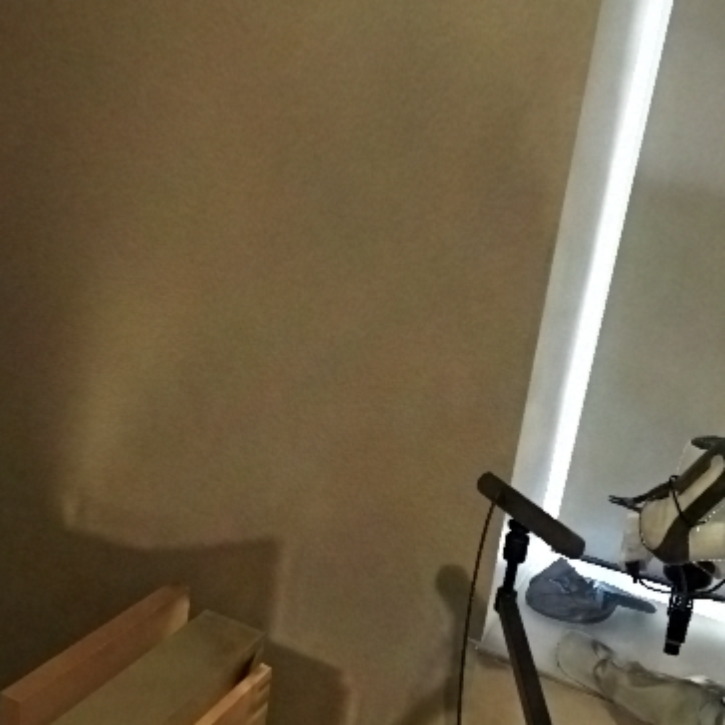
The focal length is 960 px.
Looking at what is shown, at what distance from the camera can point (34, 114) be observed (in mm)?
1812

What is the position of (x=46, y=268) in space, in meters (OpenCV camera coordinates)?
(-0.610, -0.182, 1.874)

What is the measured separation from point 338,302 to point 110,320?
488 millimetres

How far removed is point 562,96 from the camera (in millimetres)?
1384

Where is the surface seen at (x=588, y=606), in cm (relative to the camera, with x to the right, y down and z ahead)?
(39.4, 42.5, 166.3)

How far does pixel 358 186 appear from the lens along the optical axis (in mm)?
1553

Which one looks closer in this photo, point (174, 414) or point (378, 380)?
point (378, 380)

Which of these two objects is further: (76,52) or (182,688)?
(76,52)

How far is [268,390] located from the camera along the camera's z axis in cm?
170.7

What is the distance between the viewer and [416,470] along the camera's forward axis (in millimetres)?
1612

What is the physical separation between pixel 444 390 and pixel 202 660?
2.008ft

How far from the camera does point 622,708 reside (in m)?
1.481

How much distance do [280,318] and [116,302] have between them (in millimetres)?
354

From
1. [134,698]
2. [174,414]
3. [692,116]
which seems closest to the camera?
[134,698]

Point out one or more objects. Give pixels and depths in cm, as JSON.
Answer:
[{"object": "blue cap", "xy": [582, 604], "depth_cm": 166.4}, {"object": "grey cap", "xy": [628, 690], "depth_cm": 148.5}]

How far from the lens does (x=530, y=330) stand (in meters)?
1.476

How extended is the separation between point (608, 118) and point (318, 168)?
48.3 centimetres

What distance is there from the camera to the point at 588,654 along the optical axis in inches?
62.74
